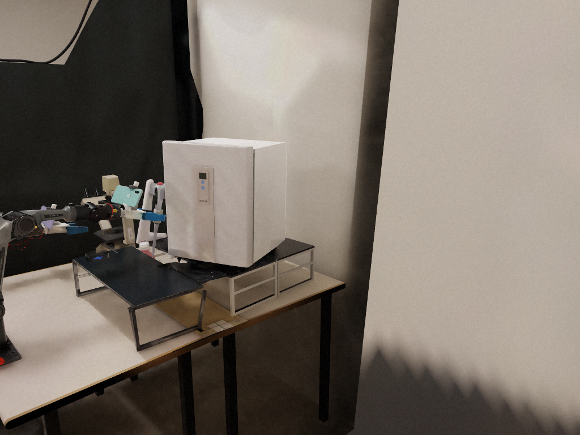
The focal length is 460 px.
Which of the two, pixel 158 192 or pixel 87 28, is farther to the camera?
pixel 87 28

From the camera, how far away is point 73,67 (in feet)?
7.262

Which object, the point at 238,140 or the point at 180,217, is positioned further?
the point at 238,140

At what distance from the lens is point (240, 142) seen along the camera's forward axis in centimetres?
179.6

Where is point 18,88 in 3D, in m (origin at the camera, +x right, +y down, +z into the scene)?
(-1.233, -0.589, 2.087)

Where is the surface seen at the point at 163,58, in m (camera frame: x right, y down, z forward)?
(-0.682, -0.860, 2.483)

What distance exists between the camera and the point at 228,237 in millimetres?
1649

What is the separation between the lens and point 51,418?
131.3cm

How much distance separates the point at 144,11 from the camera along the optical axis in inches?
93.35

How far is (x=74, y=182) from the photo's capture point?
7.628ft

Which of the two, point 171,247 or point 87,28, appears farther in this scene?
point 87,28

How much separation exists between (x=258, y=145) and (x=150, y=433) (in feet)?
4.831

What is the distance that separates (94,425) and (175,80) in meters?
1.824

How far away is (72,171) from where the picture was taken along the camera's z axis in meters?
2.310

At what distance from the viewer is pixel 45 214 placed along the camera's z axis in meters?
1.529

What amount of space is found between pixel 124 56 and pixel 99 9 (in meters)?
0.239

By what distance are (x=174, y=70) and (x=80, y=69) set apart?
0.488 m
